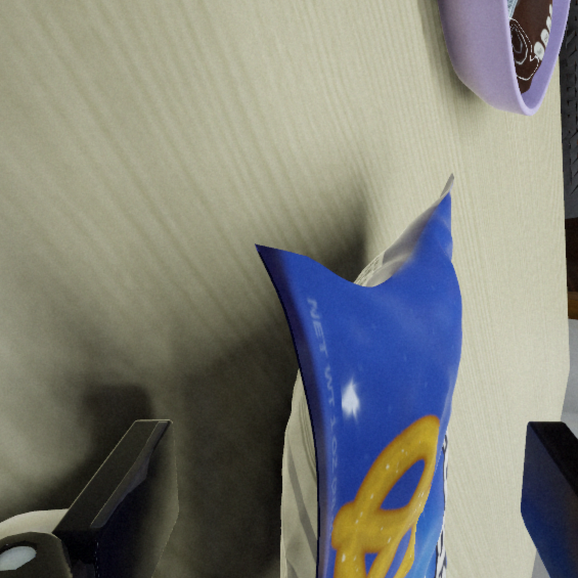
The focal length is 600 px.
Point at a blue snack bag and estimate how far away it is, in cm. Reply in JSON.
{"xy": [387, 522], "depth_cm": 11.6}
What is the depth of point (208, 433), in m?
0.140
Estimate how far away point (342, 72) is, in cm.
18.2
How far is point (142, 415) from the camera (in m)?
0.121
